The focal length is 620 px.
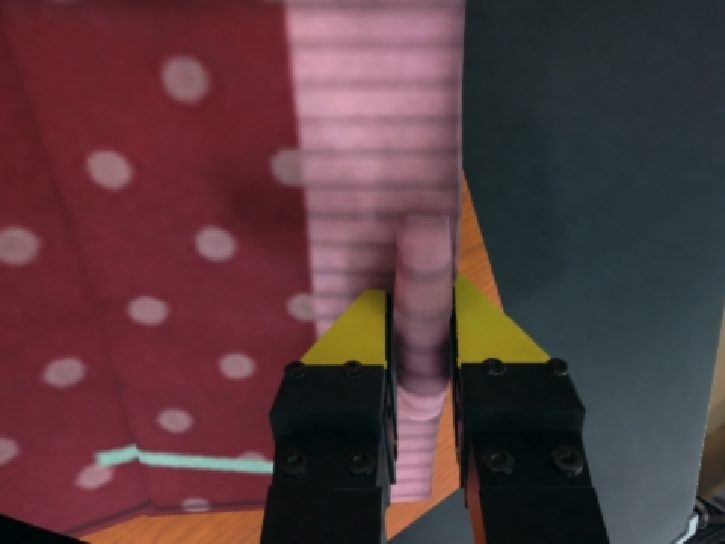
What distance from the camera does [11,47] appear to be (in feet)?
0.378

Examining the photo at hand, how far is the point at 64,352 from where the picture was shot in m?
0.149

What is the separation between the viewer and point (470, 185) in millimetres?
294

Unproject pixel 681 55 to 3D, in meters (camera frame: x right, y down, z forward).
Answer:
(0.166, -0.113, 0.315)

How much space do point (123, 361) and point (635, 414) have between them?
0.442 meters

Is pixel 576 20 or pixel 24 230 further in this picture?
pixel 576 20

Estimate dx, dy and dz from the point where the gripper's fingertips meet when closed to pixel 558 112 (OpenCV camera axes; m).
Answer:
(0.080, -0.088, 0.146)

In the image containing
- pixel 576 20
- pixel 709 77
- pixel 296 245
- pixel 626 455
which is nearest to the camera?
pixel 296 245

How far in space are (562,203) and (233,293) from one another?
232mm

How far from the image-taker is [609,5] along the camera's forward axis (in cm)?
27.8

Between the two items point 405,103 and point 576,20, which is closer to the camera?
point 405,103

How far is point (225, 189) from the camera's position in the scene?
131 mm

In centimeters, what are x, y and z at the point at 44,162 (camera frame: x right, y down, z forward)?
(-6.3, -2.2, 12.7)

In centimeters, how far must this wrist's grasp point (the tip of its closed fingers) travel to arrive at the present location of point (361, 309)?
1.9

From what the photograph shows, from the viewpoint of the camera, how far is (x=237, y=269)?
0.468 ft

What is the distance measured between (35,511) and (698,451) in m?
0.600

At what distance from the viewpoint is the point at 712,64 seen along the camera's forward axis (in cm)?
32.8

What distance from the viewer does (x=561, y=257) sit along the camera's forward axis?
350 mm

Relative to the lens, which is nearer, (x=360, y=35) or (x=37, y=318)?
(x=360, y=35)

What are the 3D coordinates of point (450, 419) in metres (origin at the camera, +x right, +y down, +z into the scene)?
(0.035, 0.059, 0.246)

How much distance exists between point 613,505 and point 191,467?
0.495 meters

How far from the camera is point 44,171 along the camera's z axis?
0.128 m

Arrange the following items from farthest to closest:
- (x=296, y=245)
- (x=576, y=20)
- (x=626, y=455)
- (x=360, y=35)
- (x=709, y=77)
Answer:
(x=626, y=455)
(x=709, y=77)
(x=576, y=20)
(x=296, y=245)
(x=360, y=35)

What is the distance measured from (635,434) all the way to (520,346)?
449 millimetres

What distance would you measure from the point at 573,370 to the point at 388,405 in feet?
1.080

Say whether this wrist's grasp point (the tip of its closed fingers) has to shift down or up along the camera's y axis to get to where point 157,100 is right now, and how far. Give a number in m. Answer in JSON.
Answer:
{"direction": "up", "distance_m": 0.043}

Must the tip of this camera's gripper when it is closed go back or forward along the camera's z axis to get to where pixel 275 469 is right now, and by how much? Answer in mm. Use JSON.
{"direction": "back", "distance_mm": 44}
